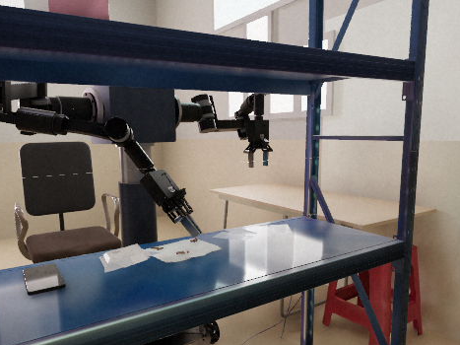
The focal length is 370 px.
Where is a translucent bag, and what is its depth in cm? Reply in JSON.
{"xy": [112, 253], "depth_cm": 93.7}
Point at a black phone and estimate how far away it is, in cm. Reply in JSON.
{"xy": [43, 281], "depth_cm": 80.1}
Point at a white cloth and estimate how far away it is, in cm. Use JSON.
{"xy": [170, 254], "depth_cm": 97.9}
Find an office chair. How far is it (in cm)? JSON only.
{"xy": [60, 156], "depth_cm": 240.0}
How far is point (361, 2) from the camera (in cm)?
213.1
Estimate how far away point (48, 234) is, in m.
2.290
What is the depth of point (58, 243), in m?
2.077
